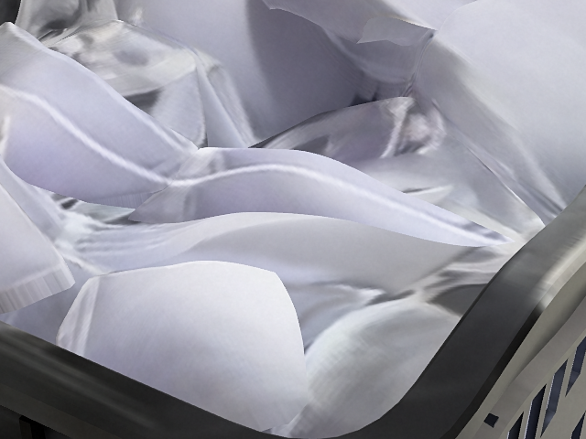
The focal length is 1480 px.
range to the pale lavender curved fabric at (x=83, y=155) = 526 millimetres.
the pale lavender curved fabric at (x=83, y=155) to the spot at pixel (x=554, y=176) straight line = 173 millimetres.
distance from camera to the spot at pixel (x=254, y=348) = 423 millimetres.
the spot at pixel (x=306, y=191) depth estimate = 483 millimetres.
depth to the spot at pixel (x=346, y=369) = 424 millimetres.
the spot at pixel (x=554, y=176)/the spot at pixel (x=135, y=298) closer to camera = The spot at pixel (x=135, y=298).
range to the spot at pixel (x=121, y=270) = 488 millimetres.
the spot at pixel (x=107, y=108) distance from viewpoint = 529 millimetres.
